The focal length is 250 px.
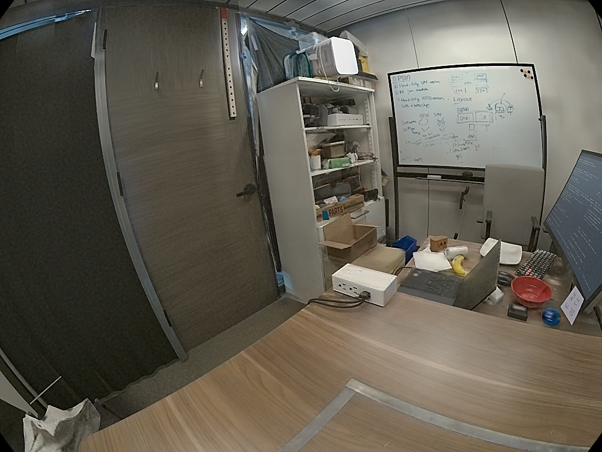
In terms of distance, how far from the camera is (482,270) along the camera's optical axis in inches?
24.08

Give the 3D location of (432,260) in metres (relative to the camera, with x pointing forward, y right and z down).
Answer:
(0.946, 0.548, 0.144)

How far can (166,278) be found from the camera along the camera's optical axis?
1.397 m

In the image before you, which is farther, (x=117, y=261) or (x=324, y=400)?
(x=117, y=261)

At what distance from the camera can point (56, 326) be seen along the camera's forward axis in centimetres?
83.7

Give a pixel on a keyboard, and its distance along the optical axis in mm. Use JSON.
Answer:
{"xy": [544, 259], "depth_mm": 718}

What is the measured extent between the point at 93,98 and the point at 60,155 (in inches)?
13.49

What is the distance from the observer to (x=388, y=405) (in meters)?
0.287

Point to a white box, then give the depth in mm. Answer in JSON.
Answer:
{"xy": [363, 286], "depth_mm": 525}

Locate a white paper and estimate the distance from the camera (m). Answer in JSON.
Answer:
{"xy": [424, 261], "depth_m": 0.951}

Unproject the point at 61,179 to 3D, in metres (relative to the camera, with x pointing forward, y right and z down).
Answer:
(0.840, -1.204, -0.235)

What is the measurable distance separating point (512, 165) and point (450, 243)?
0.739m

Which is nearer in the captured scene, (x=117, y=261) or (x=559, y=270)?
(x=559, y=270)

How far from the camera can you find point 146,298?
49.76 inches

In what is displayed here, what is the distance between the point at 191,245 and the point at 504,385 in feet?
5.324

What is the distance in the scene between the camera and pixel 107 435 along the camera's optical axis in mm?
224

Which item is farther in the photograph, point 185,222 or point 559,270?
point 185,222

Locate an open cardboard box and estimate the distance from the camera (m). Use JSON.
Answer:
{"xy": [345, 236], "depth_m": 1.757}

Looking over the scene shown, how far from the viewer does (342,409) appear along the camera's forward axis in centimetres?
29.7

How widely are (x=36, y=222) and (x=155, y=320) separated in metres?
0.924

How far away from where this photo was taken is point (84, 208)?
970 mm

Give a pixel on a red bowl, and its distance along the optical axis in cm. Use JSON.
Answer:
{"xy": [524, 285], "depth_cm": 62.0}
